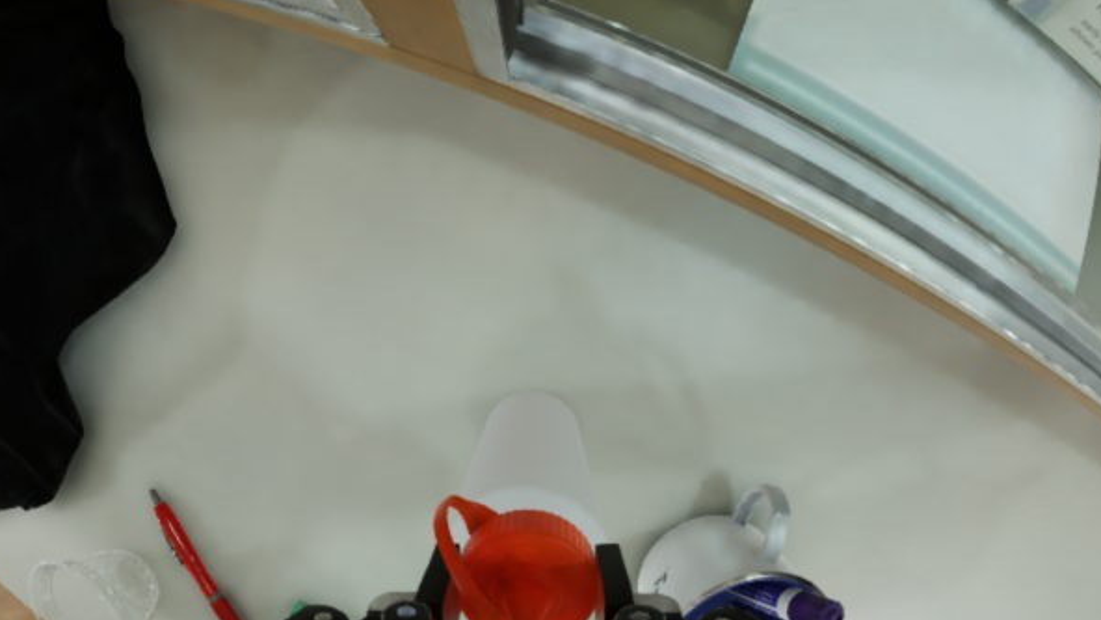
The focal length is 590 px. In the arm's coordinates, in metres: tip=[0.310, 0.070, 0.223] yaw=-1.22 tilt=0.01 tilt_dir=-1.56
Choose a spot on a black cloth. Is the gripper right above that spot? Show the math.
Black cloth: at (36, 140)
Where the gripper would land: (533, 434)
Error right in the image: about -0.283 m
Error up in the image: about 0.172 m
Image right, in the arm's axes = (cos(yaw), sin(yaw)) = (cos(-1.22), sin(-1.22)) = (0.344, -0.939)
Image up, in the arm's axes = (-sin(yaw), cos(yaw)) = (0.939, 0.344)
Move = error right * image right + error up * image up = -0.283 * (0.344, -0.939) + 0.172 * (0.939, 0.344) = (0.064, 0.325) m
Target = tip + move = (0.310, 0.070) + (0.064, 0.325) = (0.374, 0.395) m
Length of the move = sqrt(0.064^2 + 0.325^2) = 0.331 m
Lined up (within 0.02 m)? 0.331 >= 0.02, so no
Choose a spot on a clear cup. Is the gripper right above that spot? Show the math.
Clear cup: at (121, 613)
Where the gripper would land: (533, 434)
Error right in the image: about -0.261 m
Error up in the image: about -0.117 m
Image right, in the arm's axes = (cos(yaw), sin(yaw)) = (cos(-1.22), sin(-1.22)) = (0.344, -0.939)
Image up, in the arm's axes = (-sin(yaw), cos(yaw)) = (0.939, 0.344)
Move = error right * image right + error up * image up = -0.261 * (0.344, -0.939) + (-0.117) * (0.939, 0.344) = (-0.200, 0.205) m
Target = tip + move = (0.310, 0.070) + (-0.200, 0.205) = (0.110, 0.275) m
Length of the move = sqrt((-0.200)^2 + 0.205^2) = 0.286 m
Lined up (within 0.02 m)? 0.286 >= 0.02, so no
